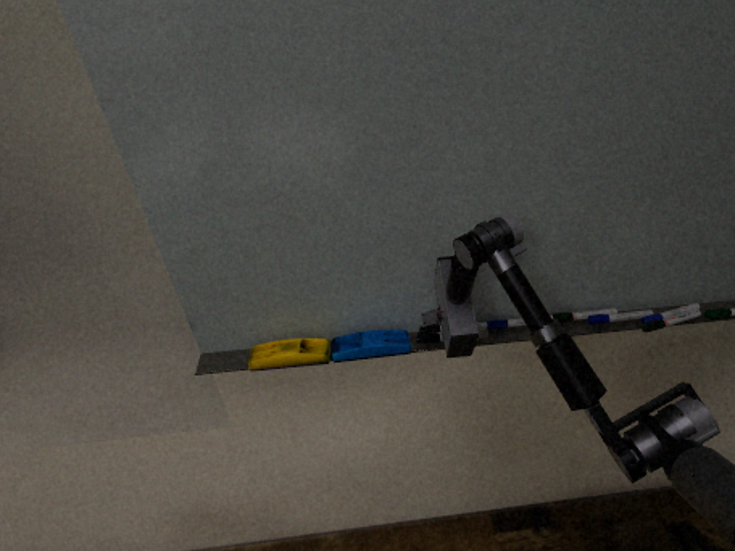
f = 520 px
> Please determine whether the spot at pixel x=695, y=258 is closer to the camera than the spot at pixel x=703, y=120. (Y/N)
N
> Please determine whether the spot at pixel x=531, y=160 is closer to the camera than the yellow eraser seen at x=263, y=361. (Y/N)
Y
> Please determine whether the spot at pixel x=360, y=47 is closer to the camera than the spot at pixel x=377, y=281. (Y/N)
Y
